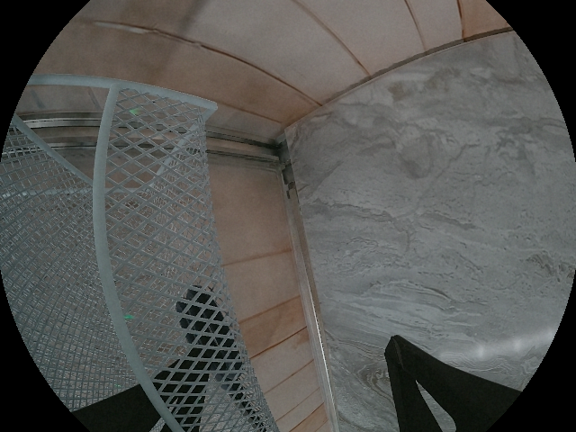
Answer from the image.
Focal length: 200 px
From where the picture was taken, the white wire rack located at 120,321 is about 4 cm away.
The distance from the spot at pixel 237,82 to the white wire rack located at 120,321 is 19 cm.
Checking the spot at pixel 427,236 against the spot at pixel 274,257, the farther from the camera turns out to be the spot at pixel 274,257.
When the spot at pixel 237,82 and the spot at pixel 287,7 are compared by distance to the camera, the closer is the spot at pixel 287,7.
